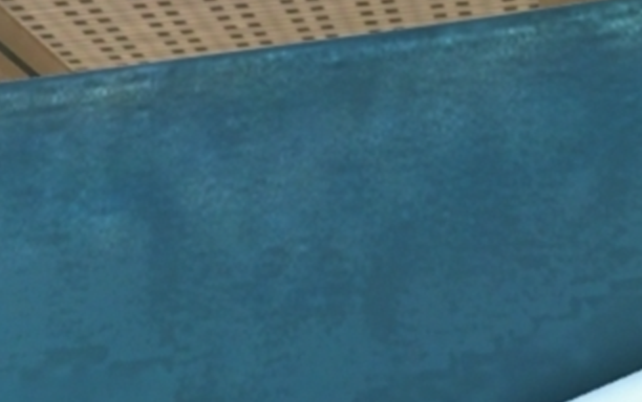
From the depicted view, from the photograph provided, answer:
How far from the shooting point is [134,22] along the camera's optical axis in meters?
1.04

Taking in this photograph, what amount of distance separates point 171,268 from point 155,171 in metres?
0.03

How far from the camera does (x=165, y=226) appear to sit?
1.150 feet

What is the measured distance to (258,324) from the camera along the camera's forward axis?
335mm

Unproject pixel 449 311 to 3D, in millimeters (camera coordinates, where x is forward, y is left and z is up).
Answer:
(322, -35, -30)

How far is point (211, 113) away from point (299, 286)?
6.1cm

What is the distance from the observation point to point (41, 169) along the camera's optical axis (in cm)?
36.6

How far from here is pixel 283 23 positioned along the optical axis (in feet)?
3.41

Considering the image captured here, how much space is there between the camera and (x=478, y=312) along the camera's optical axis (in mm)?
320

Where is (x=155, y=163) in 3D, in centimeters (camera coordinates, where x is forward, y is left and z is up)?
(35.7, 4.9, 1.1)

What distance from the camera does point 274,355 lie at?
331 mm

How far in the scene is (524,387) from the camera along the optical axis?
311 millimetres

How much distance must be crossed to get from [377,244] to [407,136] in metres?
0.03

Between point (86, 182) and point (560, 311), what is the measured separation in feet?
0.48

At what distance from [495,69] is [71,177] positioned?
132 millimetres

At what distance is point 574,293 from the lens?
12.40 inches

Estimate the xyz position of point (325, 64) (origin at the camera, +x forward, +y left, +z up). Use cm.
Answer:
(35.3, -0.1, 4.1)

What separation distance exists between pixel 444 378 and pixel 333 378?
3.1 cm
